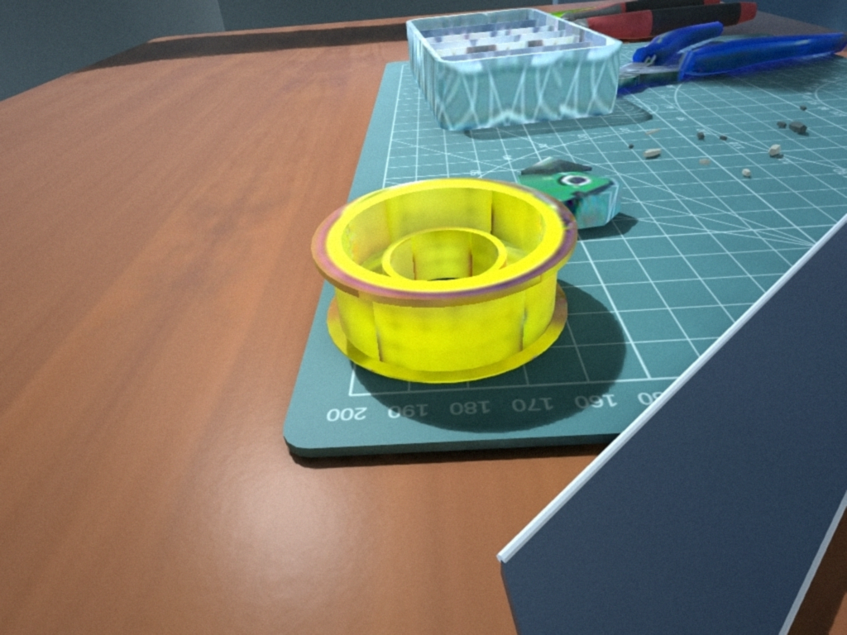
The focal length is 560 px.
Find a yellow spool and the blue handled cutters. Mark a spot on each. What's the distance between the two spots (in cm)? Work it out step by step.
Yellow spool: at (409, 330), depth ≈ 9.4 cm
Blue handled cutters: at (649, 65), depth ≈ 25.8 cm
Gap in the image plane ≈ 15.7 cm
Depth gap = 25.8 - 9.4 = 16.4 cm
Distance = √(gap in the image plane² + depth gap²) = √(15.7² + 16.4²) = 22.7 cm
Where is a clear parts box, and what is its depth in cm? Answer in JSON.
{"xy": [523, 60], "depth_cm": 20.2}
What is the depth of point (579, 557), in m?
0.066
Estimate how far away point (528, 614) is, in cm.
6.1
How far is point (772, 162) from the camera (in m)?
0.166
